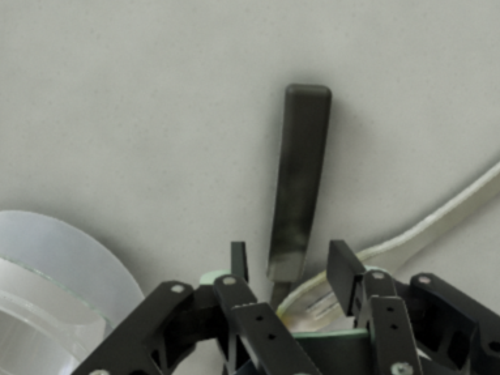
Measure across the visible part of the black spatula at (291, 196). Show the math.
True size ≈ 2.3 cm
Edges: (275, 195), (316, 199)
Size in the image = √((316 − 275)² + (199 − 195)²) = 41 px
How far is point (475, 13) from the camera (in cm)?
13.3
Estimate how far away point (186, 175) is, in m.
0.196
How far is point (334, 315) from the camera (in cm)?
23.2
